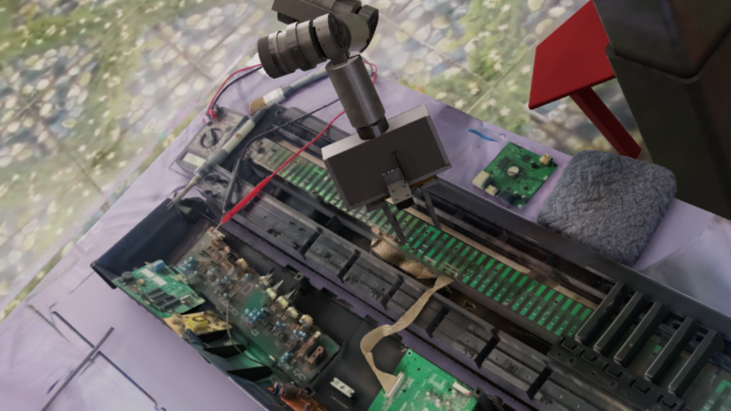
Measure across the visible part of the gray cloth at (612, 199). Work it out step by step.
Physical size: about 15.8 cm
Edges: (560, 175), (660, 223)
Size in pixels = sqrt((660 - 560)^2 + (223 - 175)^2) = 111 px
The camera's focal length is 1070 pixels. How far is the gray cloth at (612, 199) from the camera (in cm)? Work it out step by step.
Distance from the camera = focal length * physical size / size in pixels = 1070 * 15.8 / 111 = 152.3 cm
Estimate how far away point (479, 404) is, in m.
1.352
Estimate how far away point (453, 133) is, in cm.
170.3
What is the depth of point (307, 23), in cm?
134.7
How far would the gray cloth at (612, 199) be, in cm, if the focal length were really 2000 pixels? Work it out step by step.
Distance from the camera = focal length * physical size / size in pixels = 2000 * 15.8 / 111 = 284.7 cm
